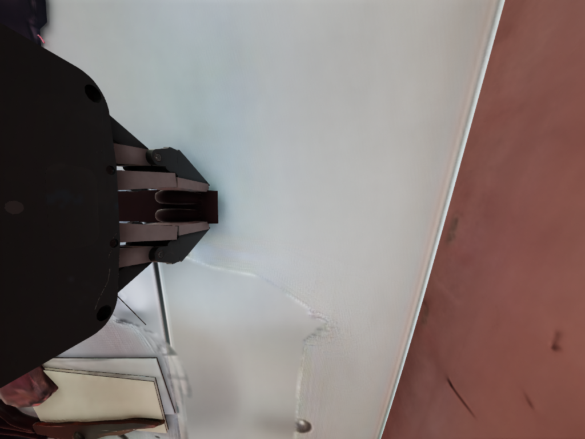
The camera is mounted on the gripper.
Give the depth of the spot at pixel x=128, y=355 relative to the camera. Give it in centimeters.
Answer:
22 centimeters
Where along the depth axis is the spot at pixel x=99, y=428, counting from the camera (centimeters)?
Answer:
24 centimeters
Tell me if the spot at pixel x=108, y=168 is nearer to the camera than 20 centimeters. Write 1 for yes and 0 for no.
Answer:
1
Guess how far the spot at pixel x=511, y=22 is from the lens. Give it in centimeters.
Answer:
31 centimeters
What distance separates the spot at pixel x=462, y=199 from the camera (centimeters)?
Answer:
38 centimeters
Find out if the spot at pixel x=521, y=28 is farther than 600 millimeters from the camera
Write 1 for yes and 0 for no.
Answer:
0
